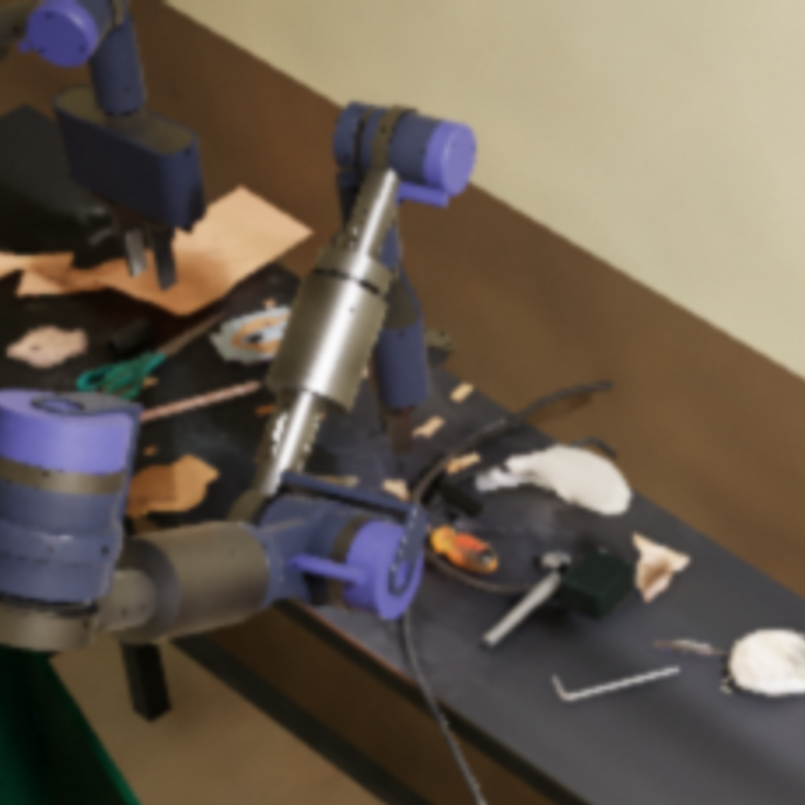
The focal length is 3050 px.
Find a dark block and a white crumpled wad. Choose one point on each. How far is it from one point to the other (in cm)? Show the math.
Dark block: at (610, 579), depth ≈ 273.9 cm
White crumpled wad: at (586, 474), depth ≈ 286.7 cm
Difference in the image plane ≈ 10.8 cm
Depth difference = 286.7 - 273.9 = 12.8 cm
Total distance = sqrt(difference in the image plane^2 + depth difference^2) = sqrt(10.8^2 + 12.8^2) = 16.7 cm
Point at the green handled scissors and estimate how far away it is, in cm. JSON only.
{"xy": [155, 358], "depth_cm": 300.5}
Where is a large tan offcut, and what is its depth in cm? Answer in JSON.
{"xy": [61, 281], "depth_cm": 309.9}
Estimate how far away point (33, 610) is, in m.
2.018
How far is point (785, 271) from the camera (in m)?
2.687
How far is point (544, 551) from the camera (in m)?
2.816
